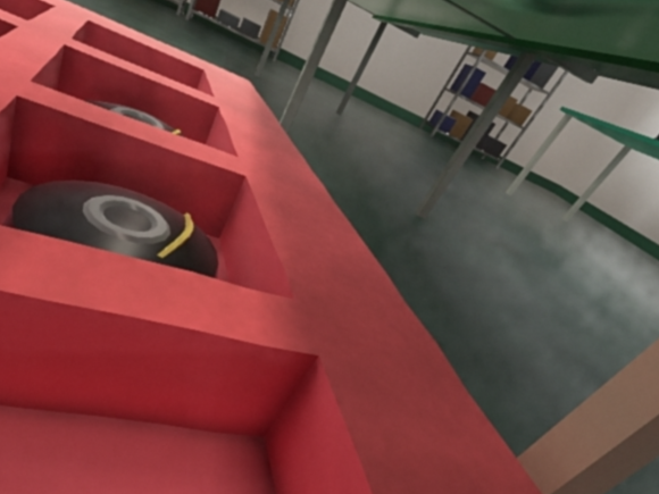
Input: Depth reading at the surface at [326, 308]?
Output: Approx. 3.1 inches.
Input: Which one is closer to the lens, the surface at [473, 131] or the surface at [413, 260], in this image?
Output: The surface at [413, 260].
Input: the surface at [486, 410] vs the surface at [77, 76], which is further away
Output: The surface at [486, 410].
Input: How far into the scene is the surface at [231, 204], counting from the camera?
Output: Approx. 4.8 inches.
Input: How far would I have to move to get from the surface at [231, 204] to the surface at [486, 410] in a straight line?
Output: Approx. 36.3 inches.
